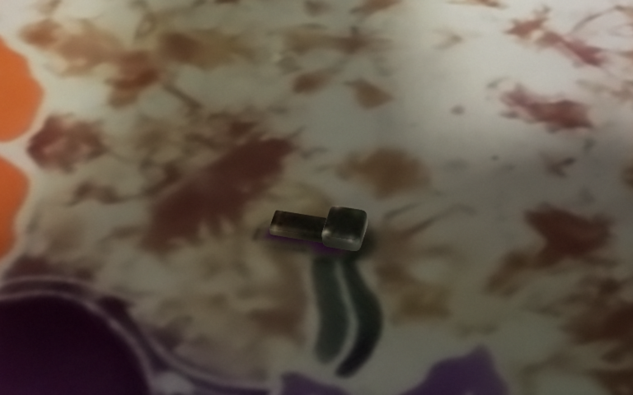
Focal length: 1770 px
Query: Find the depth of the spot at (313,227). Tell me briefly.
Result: Looks like 0.502 meters.
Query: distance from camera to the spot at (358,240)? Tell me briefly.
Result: It's about 0.495 meters away.
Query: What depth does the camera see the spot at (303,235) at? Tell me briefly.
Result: Close to 0.501 meters.
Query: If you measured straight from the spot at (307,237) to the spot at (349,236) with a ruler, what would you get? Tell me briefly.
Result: Somewhere around 0.013 meters.
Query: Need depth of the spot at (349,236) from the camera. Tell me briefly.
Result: 0.495 meters or so.
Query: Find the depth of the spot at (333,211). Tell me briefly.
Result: 0.500 meters from the camera.
